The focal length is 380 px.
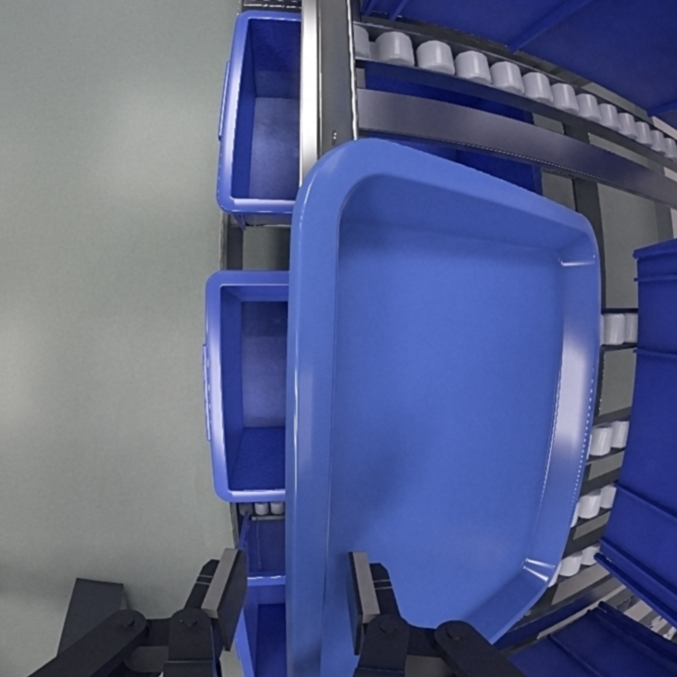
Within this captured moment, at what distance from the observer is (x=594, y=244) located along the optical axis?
0.231 m

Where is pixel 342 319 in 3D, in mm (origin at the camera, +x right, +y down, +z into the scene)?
(1, -7, 138)

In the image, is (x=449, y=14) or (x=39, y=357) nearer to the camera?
(x=449, y=14)

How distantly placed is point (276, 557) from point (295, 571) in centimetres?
60.1

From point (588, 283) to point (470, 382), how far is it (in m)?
0.141

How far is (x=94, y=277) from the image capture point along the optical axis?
748mm

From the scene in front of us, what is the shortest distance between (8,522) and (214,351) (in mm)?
894

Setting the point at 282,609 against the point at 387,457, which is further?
the point at 282,609

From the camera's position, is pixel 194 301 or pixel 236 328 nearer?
pixel 236 328

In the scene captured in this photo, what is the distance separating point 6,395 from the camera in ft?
2.204

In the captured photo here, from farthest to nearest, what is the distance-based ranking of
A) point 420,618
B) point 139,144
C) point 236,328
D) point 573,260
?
point 139,144
point 236,328
point 573,260
point 420,618

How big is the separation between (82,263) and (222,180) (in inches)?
20.50

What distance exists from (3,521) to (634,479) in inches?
50.72

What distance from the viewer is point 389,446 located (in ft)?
0.515

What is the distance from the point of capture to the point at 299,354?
0.098 meters

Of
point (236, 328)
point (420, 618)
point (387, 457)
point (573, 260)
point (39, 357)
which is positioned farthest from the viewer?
point (39, 357)

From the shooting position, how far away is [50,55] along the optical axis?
0.606 metres

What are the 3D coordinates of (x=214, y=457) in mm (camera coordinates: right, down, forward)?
(-165, 164, 483)

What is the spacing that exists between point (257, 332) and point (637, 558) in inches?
26.67

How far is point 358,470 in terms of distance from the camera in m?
0.148

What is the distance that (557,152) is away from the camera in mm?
250

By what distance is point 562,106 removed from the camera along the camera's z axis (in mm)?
253

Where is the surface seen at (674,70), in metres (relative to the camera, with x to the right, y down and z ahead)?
(0.307, -0.226, 0.185)
